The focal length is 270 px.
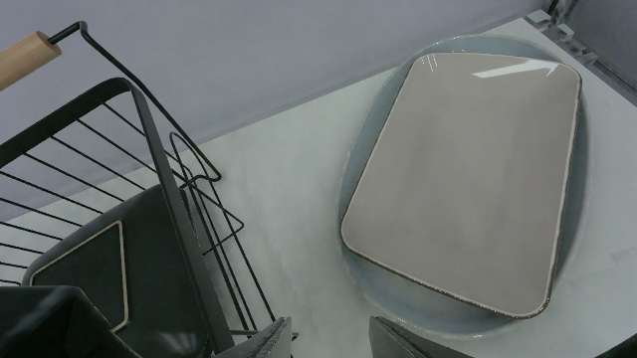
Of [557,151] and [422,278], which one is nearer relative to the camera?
[422,278]

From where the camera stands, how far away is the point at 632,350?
0.077 feet

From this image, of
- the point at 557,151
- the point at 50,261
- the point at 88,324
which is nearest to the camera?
the point at 88,324

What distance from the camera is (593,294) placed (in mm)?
209

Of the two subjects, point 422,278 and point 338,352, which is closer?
point 422,278

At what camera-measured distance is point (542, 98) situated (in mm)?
267

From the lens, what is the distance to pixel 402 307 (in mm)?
218

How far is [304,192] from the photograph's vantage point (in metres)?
0.317

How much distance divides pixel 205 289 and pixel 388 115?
9.13 inches

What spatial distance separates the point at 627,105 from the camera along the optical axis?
0.270 meters

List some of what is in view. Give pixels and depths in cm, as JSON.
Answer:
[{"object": "black wire dish rack", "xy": [31, 56], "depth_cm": 20.3}, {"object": "squarish plate", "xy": [450, 203], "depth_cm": 25.3}]

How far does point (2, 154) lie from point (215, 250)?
21.5cm

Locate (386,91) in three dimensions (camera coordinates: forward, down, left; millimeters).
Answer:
(318, -101, -79)

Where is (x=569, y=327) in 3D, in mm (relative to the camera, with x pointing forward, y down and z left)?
(204, 111, -187)

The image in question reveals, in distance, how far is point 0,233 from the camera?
421mm

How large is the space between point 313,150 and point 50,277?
0.290 metres

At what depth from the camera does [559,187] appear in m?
0.211

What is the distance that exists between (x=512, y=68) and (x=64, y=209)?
0.612 m
